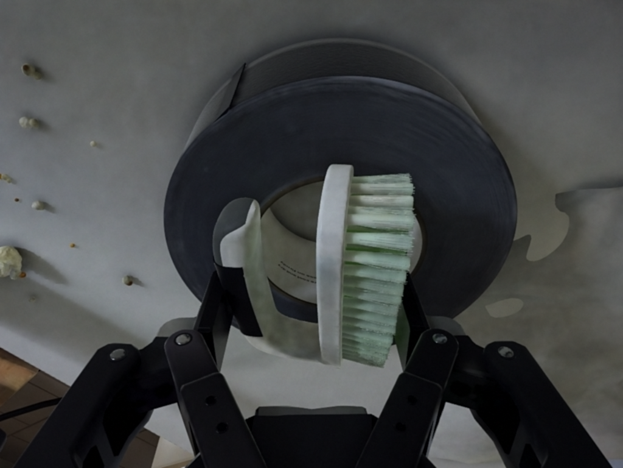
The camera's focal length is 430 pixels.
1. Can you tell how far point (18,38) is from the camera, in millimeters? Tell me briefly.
In camera coordinates, point (18,38) has a depth of 184 mm.
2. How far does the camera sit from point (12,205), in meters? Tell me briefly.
Relative to the camera, point (12,205) sits at a depth of 0.241 m.
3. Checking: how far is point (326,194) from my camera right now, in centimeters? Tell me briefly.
Point (326,194) appears at a camera distance of 12.8 cm.
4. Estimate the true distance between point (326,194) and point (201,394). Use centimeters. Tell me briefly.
distance from point (326,194) to point (201,394) is roughly 6.4 cm
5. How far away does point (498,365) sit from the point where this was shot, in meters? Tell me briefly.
The camera sees point (498,365) at a depth of 0.125 m.
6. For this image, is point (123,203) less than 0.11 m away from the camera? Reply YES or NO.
NO
